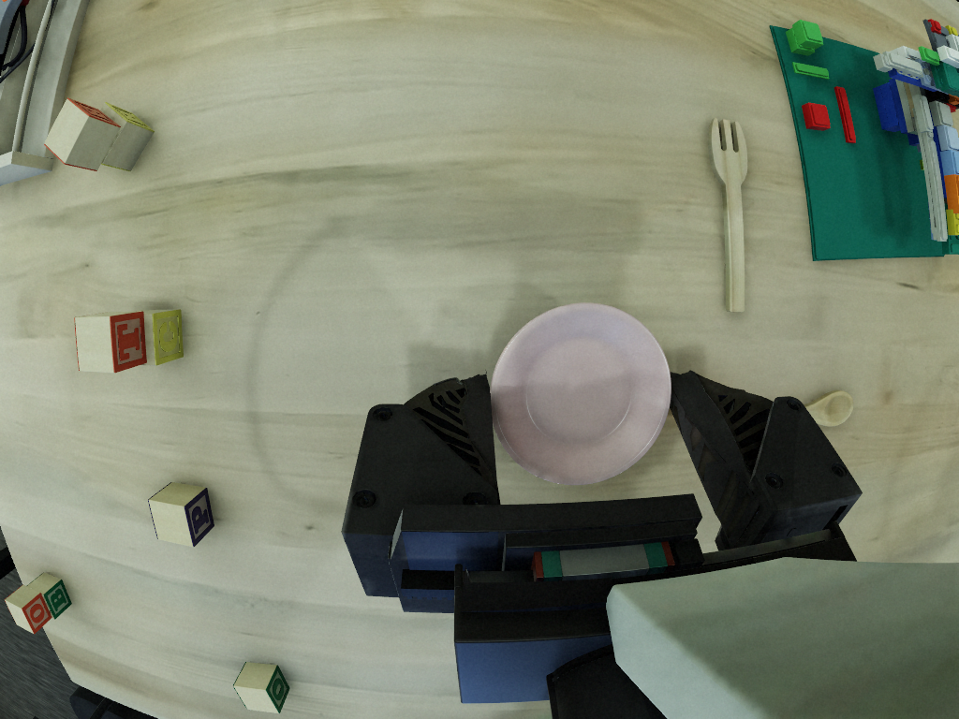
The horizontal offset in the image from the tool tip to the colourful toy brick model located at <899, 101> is 243 millimetres right.
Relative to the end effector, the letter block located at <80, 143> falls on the left.
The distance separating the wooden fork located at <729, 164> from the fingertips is 153 millimetres.
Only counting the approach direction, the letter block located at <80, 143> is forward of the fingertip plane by 51 millimetres.
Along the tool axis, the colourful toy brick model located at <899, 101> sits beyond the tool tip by 96 millimetres.
